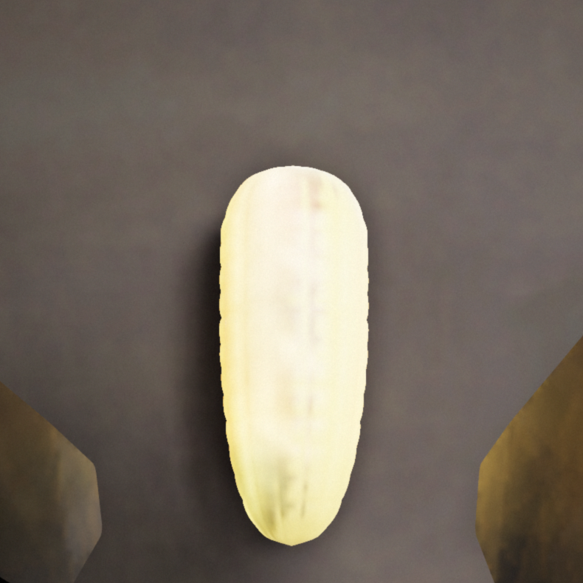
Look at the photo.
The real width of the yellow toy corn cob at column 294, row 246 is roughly 3.2 cm.
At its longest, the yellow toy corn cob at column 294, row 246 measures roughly 8.0 cm.
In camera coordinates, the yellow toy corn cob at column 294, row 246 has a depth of 14.2 cm.
